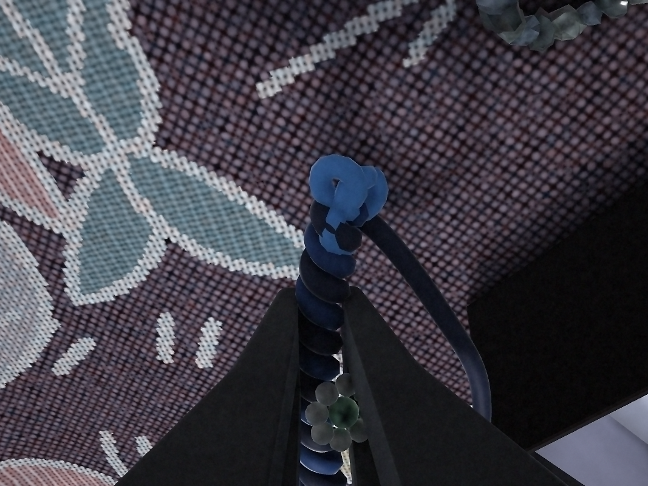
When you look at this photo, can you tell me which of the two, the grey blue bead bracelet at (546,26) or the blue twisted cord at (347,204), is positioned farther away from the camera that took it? the grey blue bead bracelet
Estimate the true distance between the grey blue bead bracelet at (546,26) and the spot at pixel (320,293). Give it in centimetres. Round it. 9 centimetres
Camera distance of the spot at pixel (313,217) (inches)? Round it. 4 inches
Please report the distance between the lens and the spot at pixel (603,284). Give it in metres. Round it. 0.17 metres
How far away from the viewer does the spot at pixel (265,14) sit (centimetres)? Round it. 16 centimetres
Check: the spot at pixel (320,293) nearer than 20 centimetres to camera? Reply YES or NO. YES
